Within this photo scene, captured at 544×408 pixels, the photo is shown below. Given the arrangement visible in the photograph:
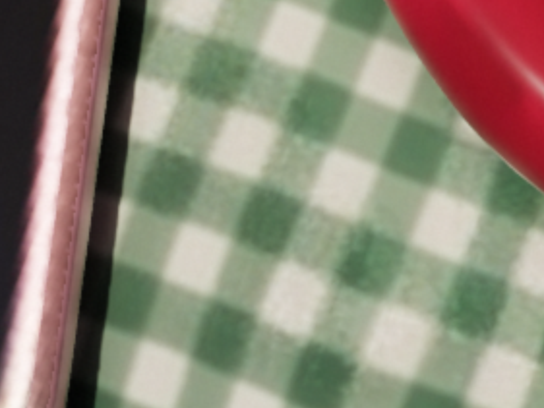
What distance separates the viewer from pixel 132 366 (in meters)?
0.502

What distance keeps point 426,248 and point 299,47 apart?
3.3 cm

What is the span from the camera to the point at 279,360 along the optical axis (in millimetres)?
500

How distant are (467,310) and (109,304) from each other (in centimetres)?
4.6

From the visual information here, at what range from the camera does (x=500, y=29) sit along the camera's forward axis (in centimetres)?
49.0

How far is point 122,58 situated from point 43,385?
52 mm

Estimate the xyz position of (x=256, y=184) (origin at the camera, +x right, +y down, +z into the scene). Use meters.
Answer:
(-0.002, -0.003, 0.510)

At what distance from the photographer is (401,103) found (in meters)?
0.512

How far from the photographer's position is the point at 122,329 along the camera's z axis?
0.504 m

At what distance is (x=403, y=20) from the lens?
50.0cm

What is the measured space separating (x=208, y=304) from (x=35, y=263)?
0.079ft

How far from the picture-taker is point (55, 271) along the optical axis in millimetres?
494

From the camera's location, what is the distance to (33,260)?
1.624ft

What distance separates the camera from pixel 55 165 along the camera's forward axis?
1.639 feet

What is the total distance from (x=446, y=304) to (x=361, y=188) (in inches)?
0.77

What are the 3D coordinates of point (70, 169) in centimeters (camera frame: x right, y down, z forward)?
(-2.6, -0.4, 49.9)

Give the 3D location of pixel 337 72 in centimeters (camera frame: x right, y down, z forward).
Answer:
(0.9, -1.7, 51.4)
